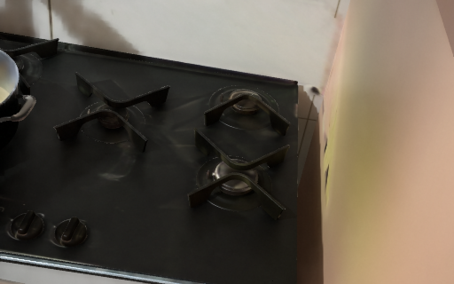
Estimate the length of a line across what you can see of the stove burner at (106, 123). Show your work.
Physical size ≈ 4.6 cm
Endpoints: (97, 121), (119, 127)
Size in pixels = sqrt((119 - 97)^2 + (127 - 121)^2) = 23 px
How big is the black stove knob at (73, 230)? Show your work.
Physical size ≈ 5.3 cm
Endpoints: (56, 240), (84, 225)
Size in pixels = sqrt((84 - 56)^2 + (240 - 225)^2) = 32 px
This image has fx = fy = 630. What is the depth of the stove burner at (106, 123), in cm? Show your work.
Distance from the camera = focal length * physical size / size in pixels = 630 * 4.6 / 23 = 126.0 cm
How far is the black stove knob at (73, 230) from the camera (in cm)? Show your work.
Distance from the camera = focal length * physical size / size in pixels = 630 * 5.3 / 32 = 104.3 cm
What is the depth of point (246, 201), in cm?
118.6
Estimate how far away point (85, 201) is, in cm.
114.4
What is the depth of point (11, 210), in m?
1.11
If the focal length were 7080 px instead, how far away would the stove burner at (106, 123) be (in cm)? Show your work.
Distance from the camera = focal length * physical size / size in pixels = 7080 * 4.6 / 23 = 1416.0 cm
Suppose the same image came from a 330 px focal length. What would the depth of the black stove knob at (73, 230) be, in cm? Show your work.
Distance from the camera = focal length * physical size / size in pixels = 330 * 5.3 / 32 = 54.7 cm
